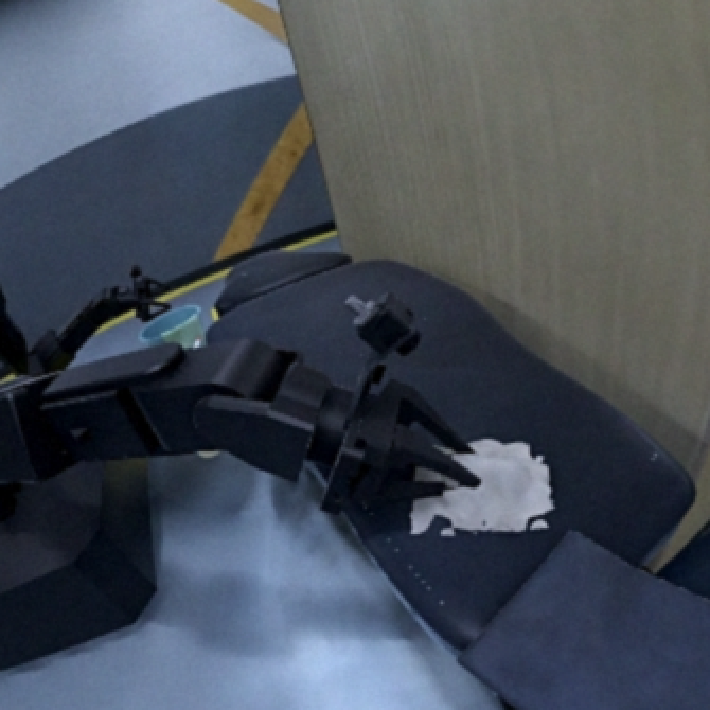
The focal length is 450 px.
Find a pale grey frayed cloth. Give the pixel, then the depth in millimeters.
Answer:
(520, 494), 287 millimeters

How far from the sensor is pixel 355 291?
0.708 m

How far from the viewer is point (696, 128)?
26.7 centimetres

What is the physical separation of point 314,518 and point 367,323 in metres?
0.748

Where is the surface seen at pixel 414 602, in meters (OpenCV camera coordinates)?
(0.038, 0.156, 0.250)

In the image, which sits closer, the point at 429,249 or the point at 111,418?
the point at 111,418

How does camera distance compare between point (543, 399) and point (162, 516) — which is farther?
point (162, 516)

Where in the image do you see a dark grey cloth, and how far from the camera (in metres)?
(639,685), 0.146 metres

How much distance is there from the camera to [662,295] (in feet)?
1.229

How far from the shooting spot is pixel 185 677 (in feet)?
1.995

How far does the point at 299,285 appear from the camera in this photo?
80.0 cm

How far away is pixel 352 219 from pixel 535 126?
683 millimetres

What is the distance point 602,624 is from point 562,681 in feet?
0.137

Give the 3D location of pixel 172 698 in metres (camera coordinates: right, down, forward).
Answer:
(-0.330, 0.588, 0.571)

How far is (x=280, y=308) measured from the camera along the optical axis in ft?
2.361

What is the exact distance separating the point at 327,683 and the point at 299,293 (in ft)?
2.137

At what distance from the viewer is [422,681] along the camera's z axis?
544mm

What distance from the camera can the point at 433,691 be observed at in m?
0.524

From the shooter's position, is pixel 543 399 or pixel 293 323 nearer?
pixel 543 399
